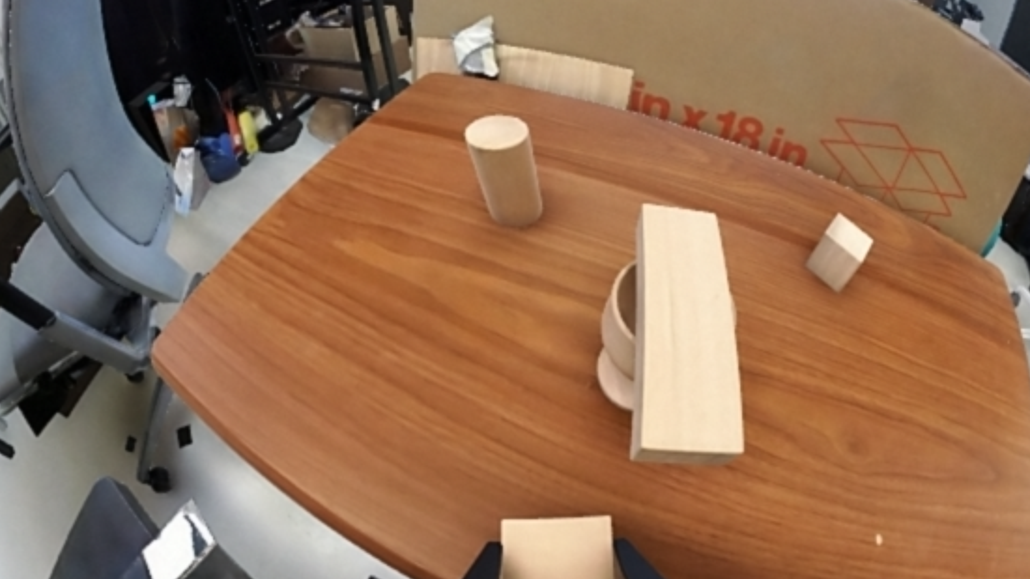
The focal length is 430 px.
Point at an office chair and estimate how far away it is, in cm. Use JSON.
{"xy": [114, 230], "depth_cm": 42.8}
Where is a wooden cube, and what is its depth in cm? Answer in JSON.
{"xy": [840, 241], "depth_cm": 20.1}
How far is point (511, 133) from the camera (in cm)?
20.2
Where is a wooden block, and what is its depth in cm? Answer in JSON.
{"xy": [563, 576], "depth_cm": 9.1}
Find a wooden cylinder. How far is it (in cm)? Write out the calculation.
Pixel: (511, 183)
Endpoints: (478, 176), (534, 165)
Apparent span = √((534 - 478)² + (176 - 165)²) = 57 px
Real span ≈ 2.9 cm
Distance from the camera = focal length × real span / apparent span = 430 × 2.9 / 57 = 21.9 cm
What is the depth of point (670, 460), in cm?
10.8
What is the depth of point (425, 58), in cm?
38.9
